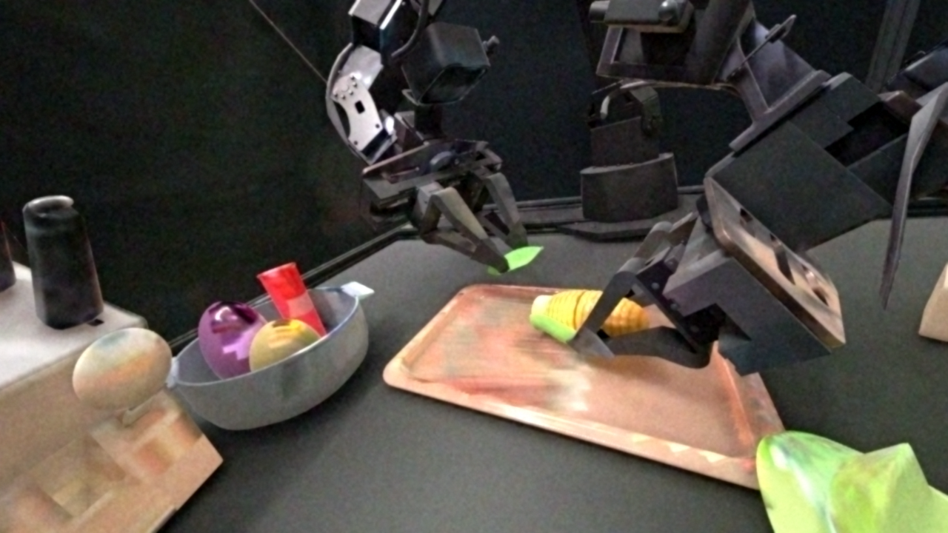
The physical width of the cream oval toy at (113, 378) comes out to 0.033 m.
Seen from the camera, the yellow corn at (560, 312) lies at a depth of 0.201 m.
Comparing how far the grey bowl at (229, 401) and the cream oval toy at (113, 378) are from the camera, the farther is the grey bowl.
